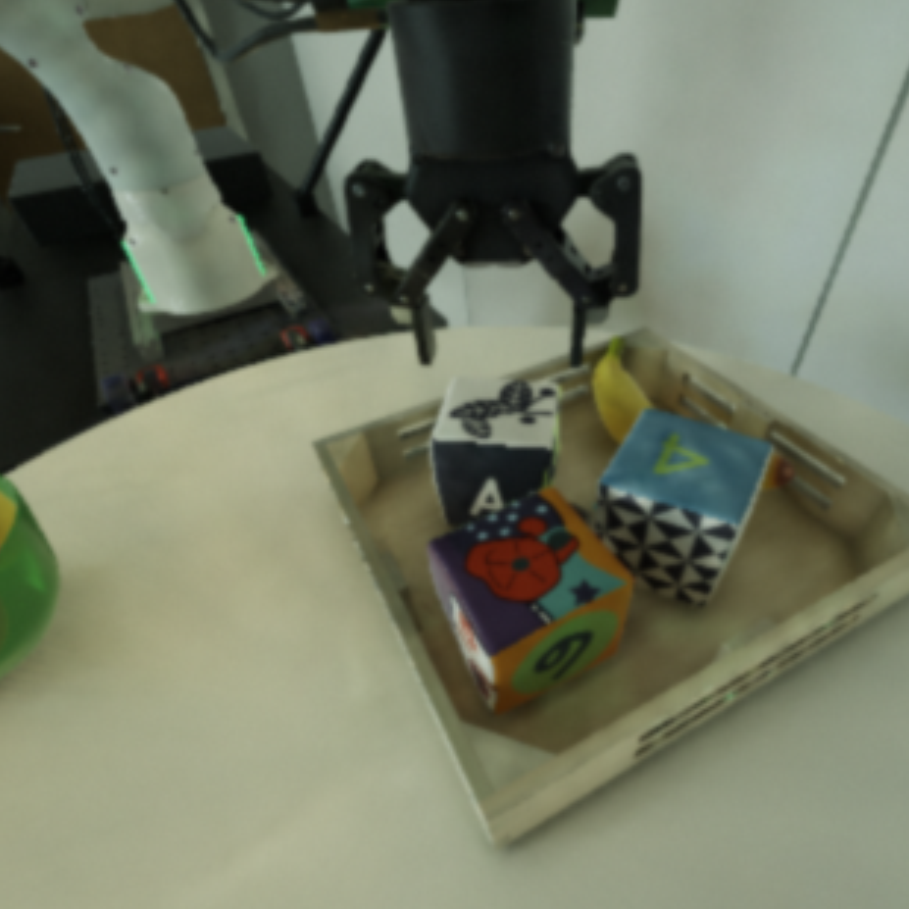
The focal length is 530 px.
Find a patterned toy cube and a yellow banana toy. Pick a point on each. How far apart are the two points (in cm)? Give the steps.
Patterned toy cube: pixel (645, 492), depth ~ 28.6 cm
Yellow banana toy: pixel (625, 413), depth ~ 40.6 cm
Difference across the image ~ 7.0 cm
Depth difference = 40.6 - 28.6 = 12.0 cm
Total distance = sqrt(difference across the image**2 + depth difference**2) = sqrt(7.0**2 + 12.0**2) = 13.9 cm
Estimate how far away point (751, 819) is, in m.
0.253
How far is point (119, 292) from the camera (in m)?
0.858
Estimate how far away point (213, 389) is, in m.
0.538
